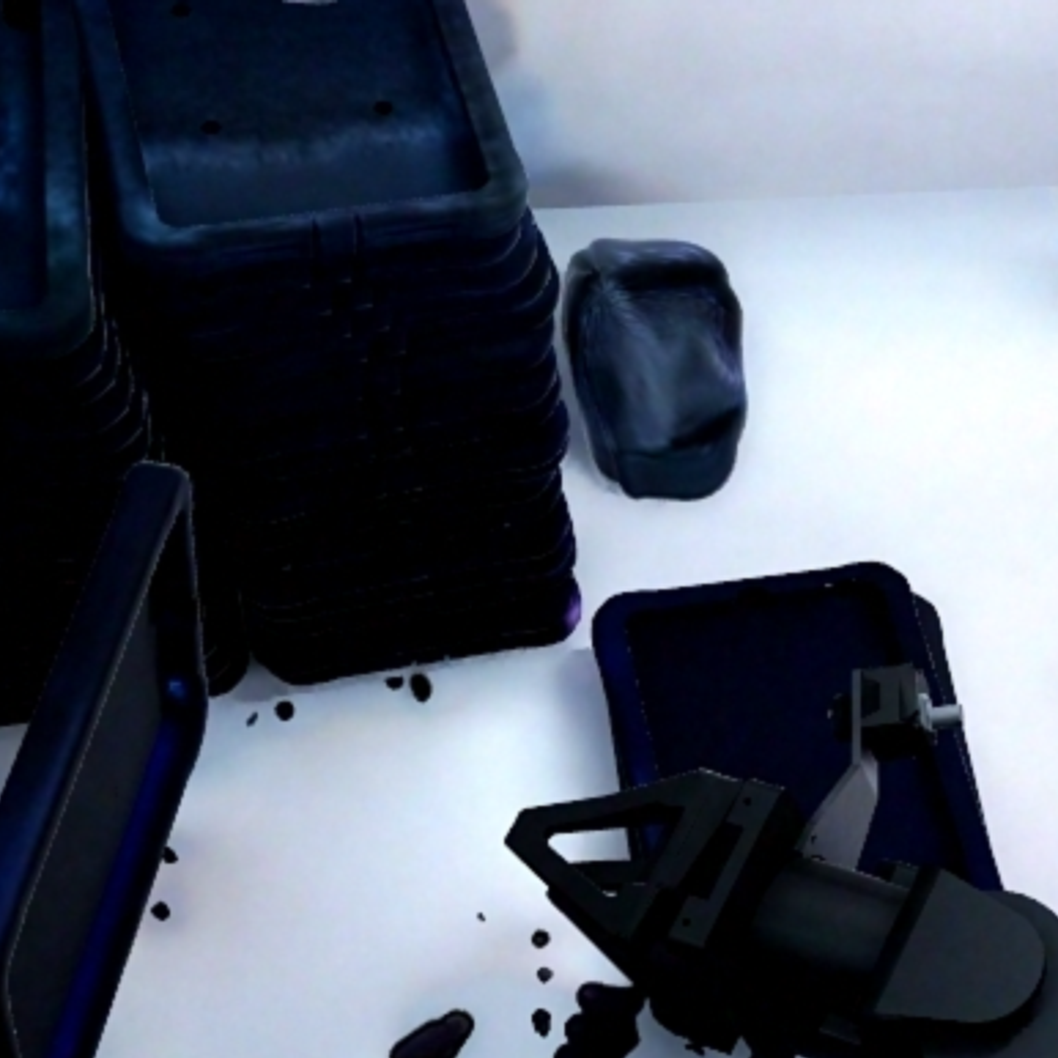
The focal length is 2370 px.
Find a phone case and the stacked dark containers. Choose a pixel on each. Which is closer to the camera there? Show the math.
Phone case: pixel (72, 826), depth ≈ 76.1 cm
Stacked dark containers: pixel (374, 557), depth ≈ 102.4 cm
Compare the depths: 76.1 < 102.4
Closer to the camera: phone case
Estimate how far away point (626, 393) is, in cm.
113.9
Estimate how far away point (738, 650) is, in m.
1.073
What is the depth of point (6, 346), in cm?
81.0
